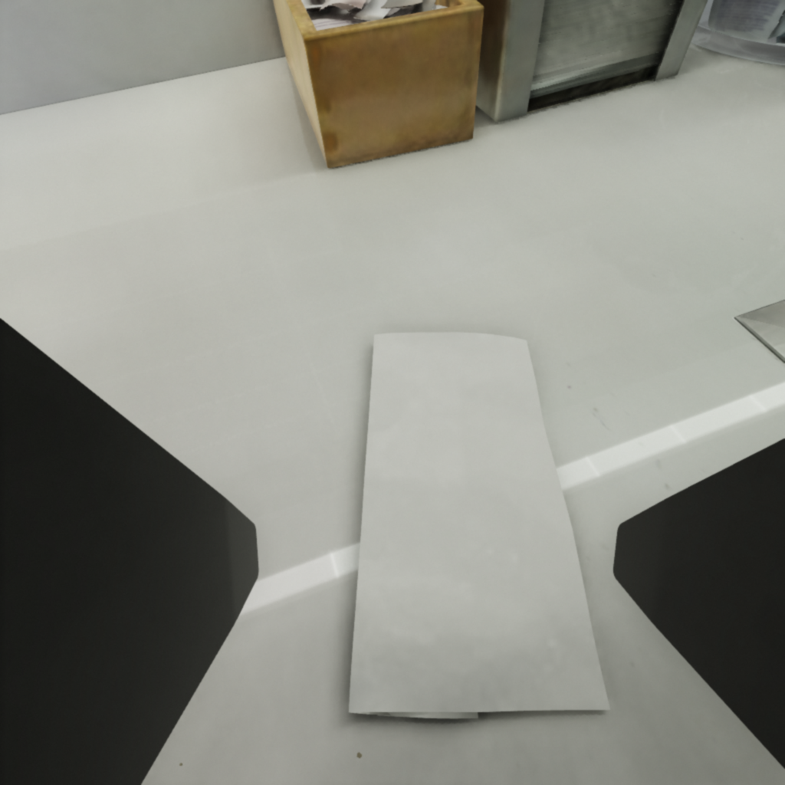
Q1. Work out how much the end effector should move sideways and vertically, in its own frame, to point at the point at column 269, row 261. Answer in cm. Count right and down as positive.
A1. [-6.8, -7.0]

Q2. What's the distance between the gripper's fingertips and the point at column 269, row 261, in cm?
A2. 16.5

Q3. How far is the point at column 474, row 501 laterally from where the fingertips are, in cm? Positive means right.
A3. +1.6

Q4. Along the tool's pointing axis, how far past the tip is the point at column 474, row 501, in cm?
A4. 3.9

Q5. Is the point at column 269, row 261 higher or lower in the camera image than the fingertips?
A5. higher

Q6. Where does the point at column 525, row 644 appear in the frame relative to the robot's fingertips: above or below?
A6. below

